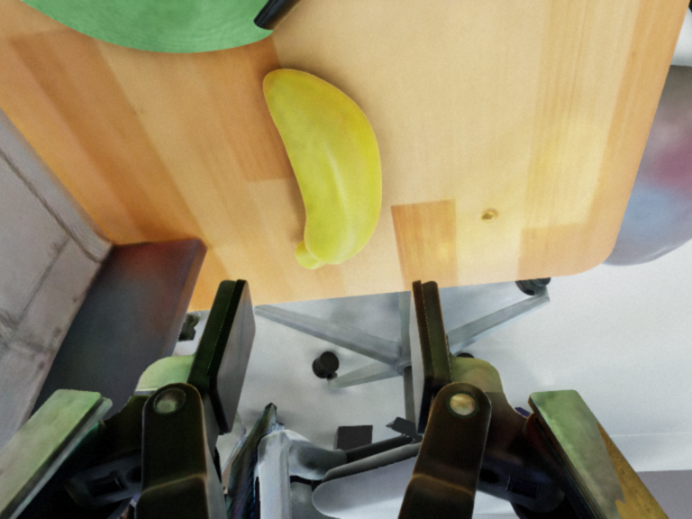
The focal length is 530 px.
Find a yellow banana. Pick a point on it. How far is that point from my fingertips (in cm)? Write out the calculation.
Where the fingertips would meet: pixel (331, 294), depth ≈ 15.4 cm
Yellow banana: pixel (348, 216), depth ≈ 19.6 cm
Forward = object depth − fingertip depth = 19.6 − 15.4 = 4.2 cm
Right of the fingertips ≈ 0.3 cm
Down from the fingertips ≈ -2.6 cm
Distance = √(forward² + right² + down²) = √(4.2² + 0.3² + (-2.6)²) = 4.9 cm
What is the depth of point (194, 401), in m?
0.11
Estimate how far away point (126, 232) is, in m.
0.25
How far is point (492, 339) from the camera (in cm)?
142.9
